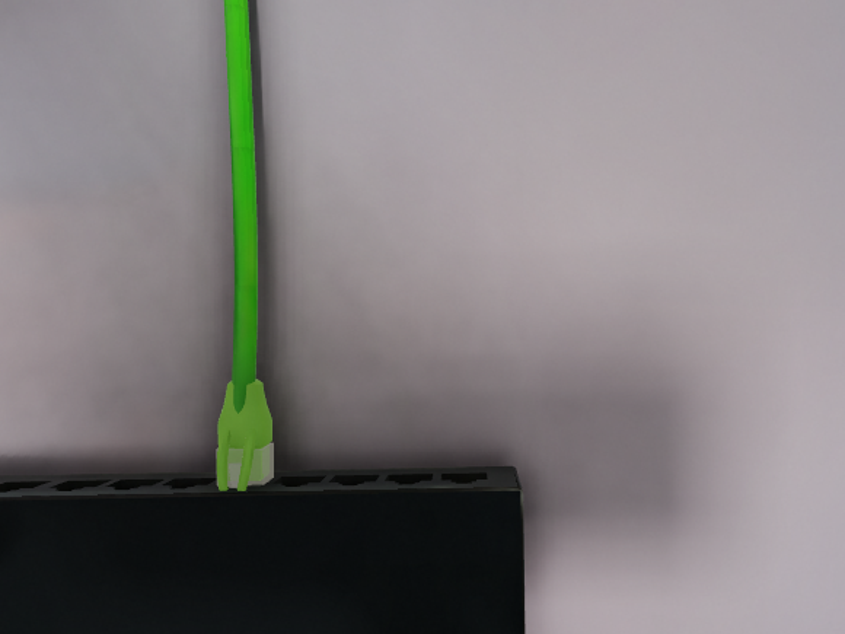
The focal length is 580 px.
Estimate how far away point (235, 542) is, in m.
0.14
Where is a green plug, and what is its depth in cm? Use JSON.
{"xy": [246, 448], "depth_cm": 14.0}
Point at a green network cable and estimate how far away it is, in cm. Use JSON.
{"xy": [244, 274], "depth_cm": 14.2}
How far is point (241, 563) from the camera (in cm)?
14.0
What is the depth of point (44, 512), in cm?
13.8
